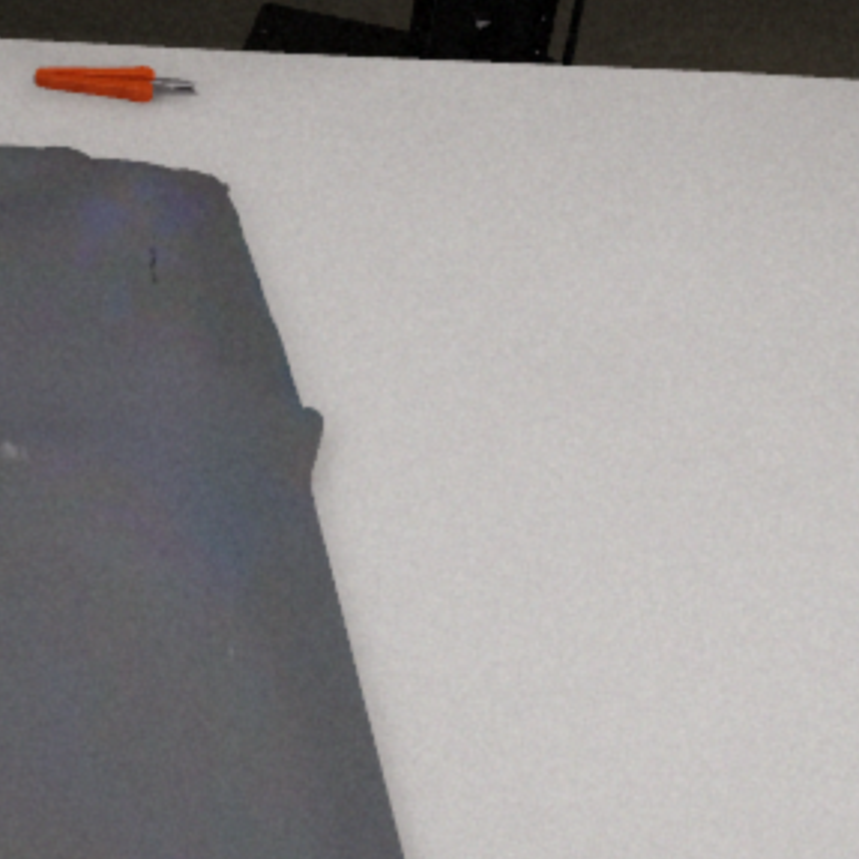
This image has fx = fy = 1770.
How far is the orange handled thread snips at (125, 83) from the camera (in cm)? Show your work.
Physical size ≈ 10.0 cm
Edge pixels: (36, 83), (197, 83)
Size in the image = 197 − 36 = 161 px
Distance from the camera = focal length × physical size / size in the image = 1770 × 10.0 / 161 = 109.9 cm
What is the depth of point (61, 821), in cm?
67.8
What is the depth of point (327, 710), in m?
0.772
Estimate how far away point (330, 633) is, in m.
0.817
